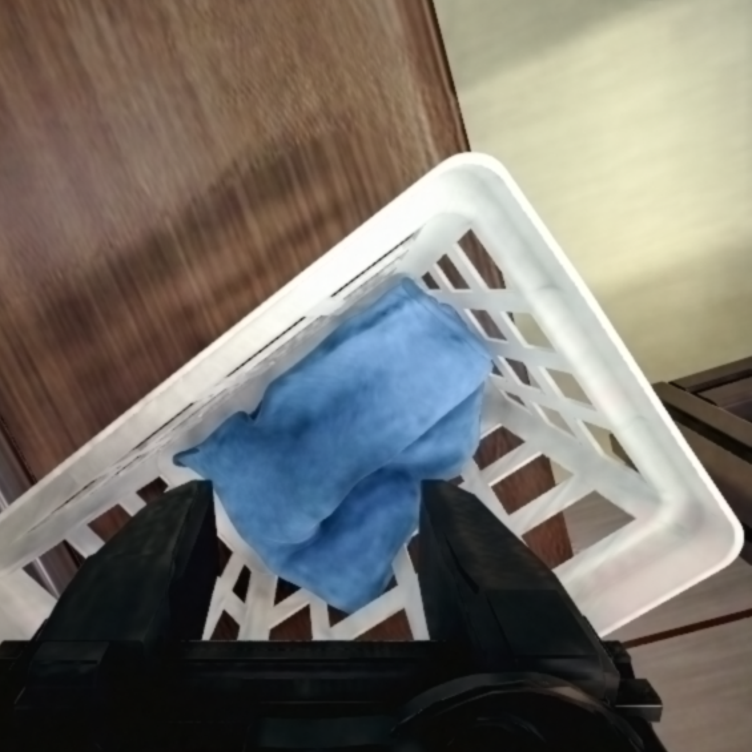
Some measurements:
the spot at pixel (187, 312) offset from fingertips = 43 mm left, 43 mm up, 48 mm forward
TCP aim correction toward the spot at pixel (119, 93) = 58 mm left, 106 mm up
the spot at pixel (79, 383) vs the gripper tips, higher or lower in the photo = higher
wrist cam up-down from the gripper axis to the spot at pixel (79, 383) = 19 mm up
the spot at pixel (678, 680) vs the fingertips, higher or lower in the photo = lower
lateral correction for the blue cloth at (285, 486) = left
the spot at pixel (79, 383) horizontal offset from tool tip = 80 mm left
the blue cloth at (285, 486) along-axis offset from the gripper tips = 26 mm
